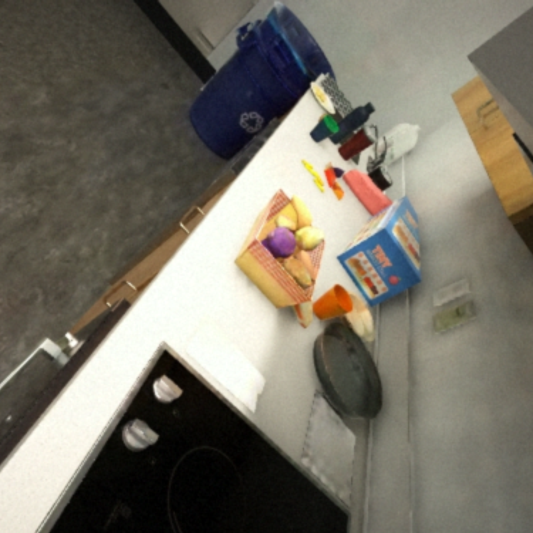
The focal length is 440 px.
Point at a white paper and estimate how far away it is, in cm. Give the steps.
Position in the image: (209, 346)
Opposite edges: (195, 332), (261, 392)
Size in the image = sqrt((261 - 195)**2 + (392 - 332)**2) = 89 px
Actual size ~ 17.0 cm
Depth = focal length * actual size / size in the image = 440 * 17.0 / 89 = 84.0 cm
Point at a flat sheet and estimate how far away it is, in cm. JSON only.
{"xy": [330, 449], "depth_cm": 88.2}
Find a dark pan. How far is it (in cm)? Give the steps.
Position in the image: (336, 367)
Opposite edges: (330, 322), (362, 419)
Size in the image = sqrt((362 - 330)**2 + (419 - 322)**2) = 102 px
Actual size ~ 23.5 cm
Depth = focal length * actual size / size in the image = 440 * 23.5 / 102 = 101.4 cm
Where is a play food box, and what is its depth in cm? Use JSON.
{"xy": [388, 245], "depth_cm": 128.5}
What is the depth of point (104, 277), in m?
1.762
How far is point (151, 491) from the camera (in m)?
0.560
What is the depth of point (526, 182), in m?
0.714
